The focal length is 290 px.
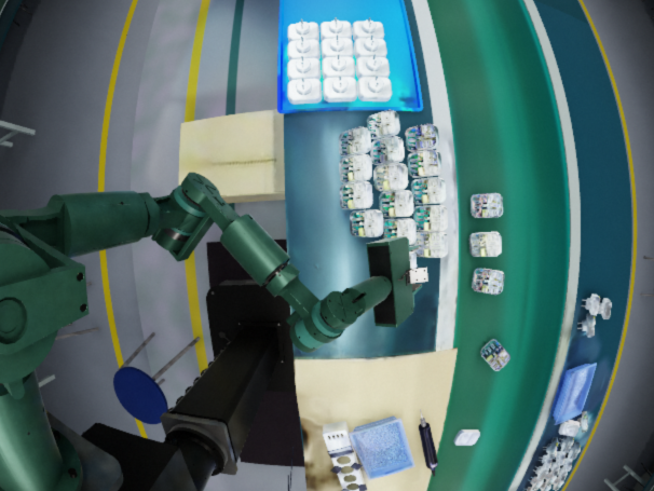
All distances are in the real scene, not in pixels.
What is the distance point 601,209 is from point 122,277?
234.0 centimetres

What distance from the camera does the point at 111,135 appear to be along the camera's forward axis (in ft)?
4.640

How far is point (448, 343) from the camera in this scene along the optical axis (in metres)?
0.695

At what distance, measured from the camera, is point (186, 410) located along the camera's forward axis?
499mm

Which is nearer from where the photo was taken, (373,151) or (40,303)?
(40,303)

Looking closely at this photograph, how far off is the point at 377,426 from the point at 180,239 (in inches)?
26.07

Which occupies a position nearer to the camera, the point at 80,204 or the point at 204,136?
the point at 80,204

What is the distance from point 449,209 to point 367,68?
0.404 meters

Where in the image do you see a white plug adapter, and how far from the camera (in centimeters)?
(363,31), 61.0 centimeters

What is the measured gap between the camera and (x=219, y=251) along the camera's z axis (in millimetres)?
1444

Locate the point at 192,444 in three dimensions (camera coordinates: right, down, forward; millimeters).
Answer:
(-253, 378, 422)

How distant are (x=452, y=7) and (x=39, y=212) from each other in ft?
3.521

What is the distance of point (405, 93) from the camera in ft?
2.133

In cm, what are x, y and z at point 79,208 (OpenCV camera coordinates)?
(-23.5, -3.4, 20.5)

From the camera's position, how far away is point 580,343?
69.2cm

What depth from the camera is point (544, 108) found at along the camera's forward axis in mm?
649

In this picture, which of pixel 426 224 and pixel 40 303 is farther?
pixel 426 224

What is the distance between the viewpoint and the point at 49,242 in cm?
18.5
